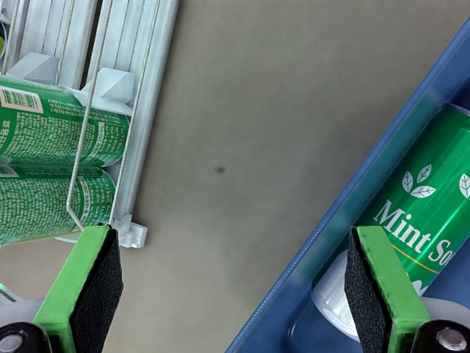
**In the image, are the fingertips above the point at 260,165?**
No.

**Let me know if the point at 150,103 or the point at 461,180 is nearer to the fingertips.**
It's the point at 461,180 that's closer.

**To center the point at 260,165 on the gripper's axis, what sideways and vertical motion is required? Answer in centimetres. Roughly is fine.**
Move 2 cm right and 6 cm down.

